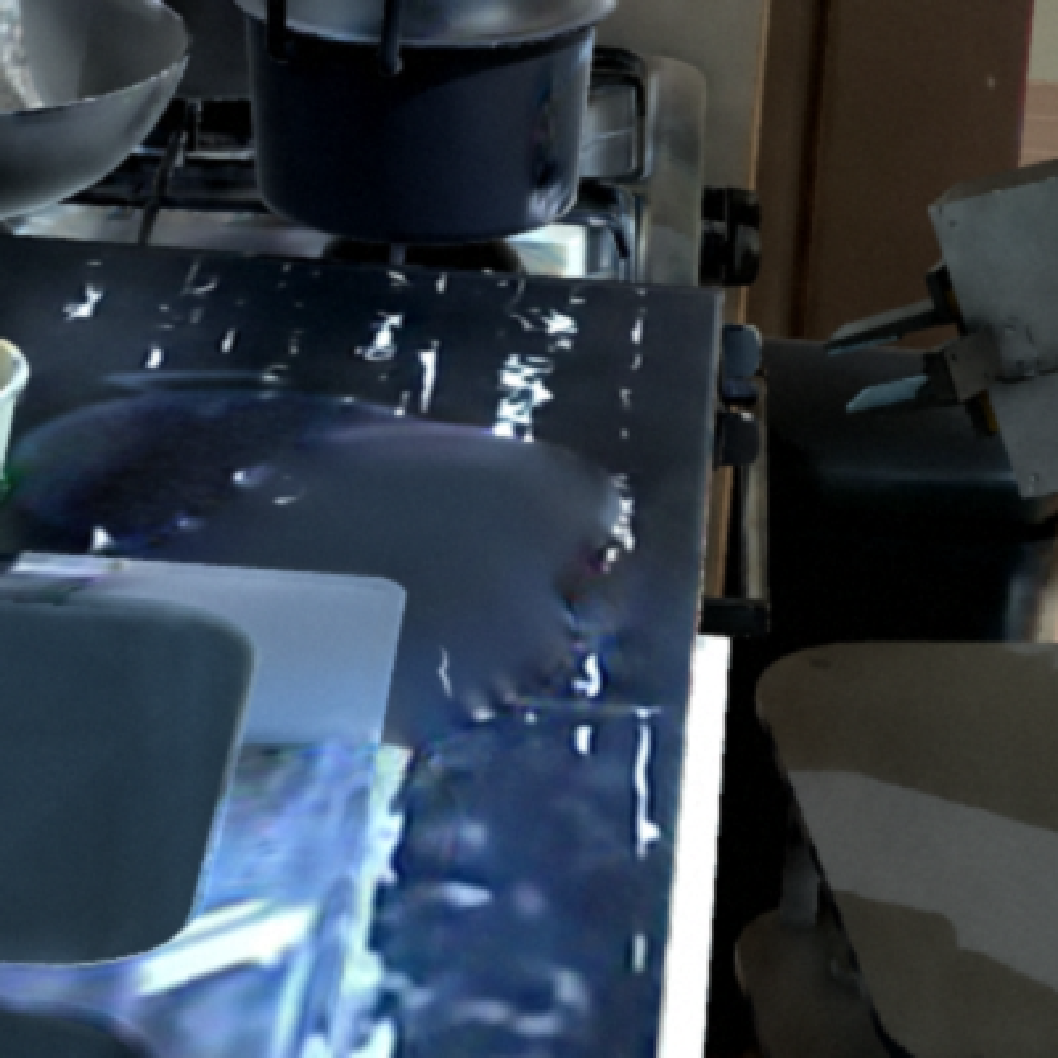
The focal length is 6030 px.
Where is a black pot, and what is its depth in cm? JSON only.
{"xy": [316, 160], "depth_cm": 285.8}
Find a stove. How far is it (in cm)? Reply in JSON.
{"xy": [149, 204], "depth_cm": 291.1}
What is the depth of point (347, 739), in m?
2.295
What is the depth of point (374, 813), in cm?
223.8
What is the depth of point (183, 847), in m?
2.426
